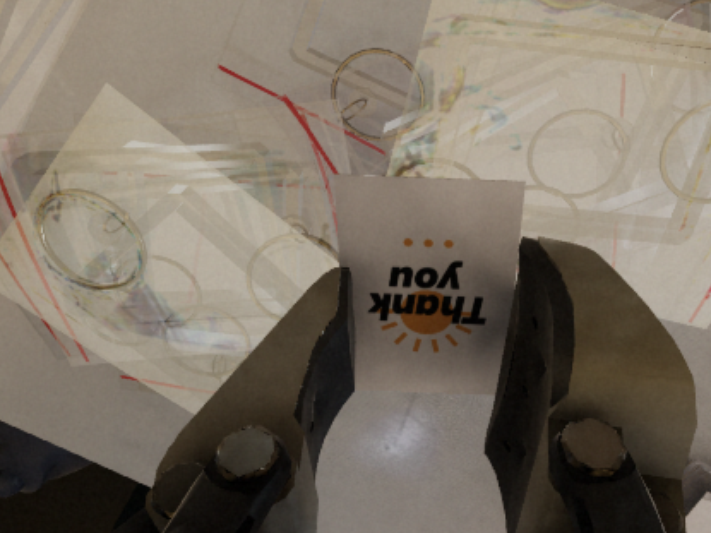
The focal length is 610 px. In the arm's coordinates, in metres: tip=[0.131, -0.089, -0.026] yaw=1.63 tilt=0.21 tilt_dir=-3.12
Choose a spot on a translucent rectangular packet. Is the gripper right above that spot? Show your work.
Translucent rectangular packet: pixel (168, 293)
Going straight down, the gripper lands at: (430, 251)
Offset right in the image ≈ -0.064 m
Offset up in the image ≈ -0.015 m
Image right, in the arm's axes = (cos(yaw), sin(yaw)) = (cos(1.63), sin(1.63)) = (-0.059, 0.998)
Image up, in the arm's axes = (-sin(yaw), cos(yaw)) = (-0.998, -0.059)
Move = offset right * image right + offset up * image up = -0.064 * (-0.059, 0.998) + (-0.015) * (-0.998, -0.059) = (0.019, -0.063) m
Target = tip + move = (0.131, -0.089) + (0.019, -0.063) = (0.150, -0.152) m
Length of the move = sqrt(0.019^2 + (-0.063)^2) = 0.066 m
Lined up (within 0.02 m)? 0.066 >= 0.02, so no
